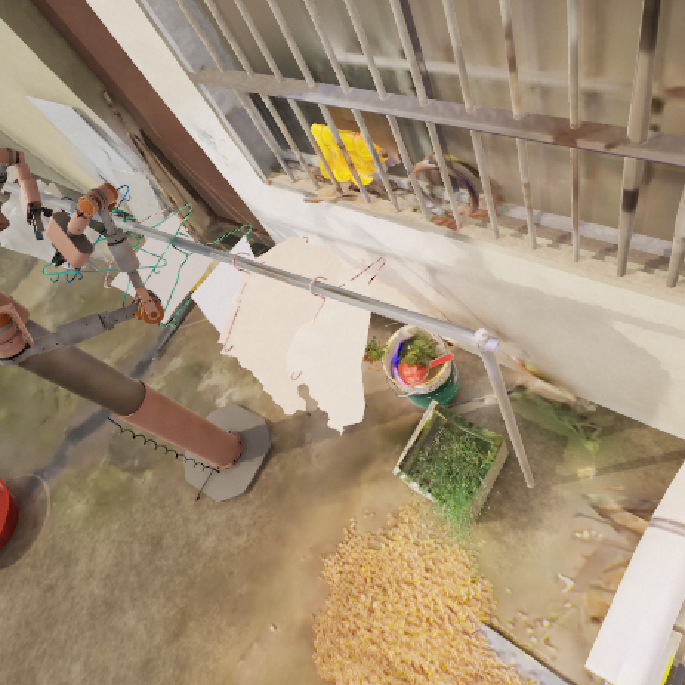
> Less than 100 centimeters from the camera: is that where the surface at (486, 441) is?
no
> Farther one, the cream garment at pixel (335, 369) or the planter box at pixel (459, 477)?
Of the cream garment at pixel (335, 369) and the planter box at pixel (459, 477), the camera is farther from the planter box.
> Guess how far the metal drying rail at pixel (343, 296) is from the lens. Measure in cm.
In camera coordinates, the metal drying rail at pixel (343, 296) has a depth of 136 centimeters.
> I want to know how far the surface at (96, 197) is from the camera. Measure in cm.
The surface at (96, 197) sits 144 centimeters from the camera.
> Find the distance between the metal drying rail at pixel (343, 296) and the surface at (221, 497). Measure in cm.
The actual distance between the metal drying rail at pixel (343, 296) and the surface at (221, 497) is close to 191 centimeters.
> Give me the depth of the surface at (221, 497). Measure in cm.
The distance from the camera to the surface at (221, 497) is 290 centimeters.
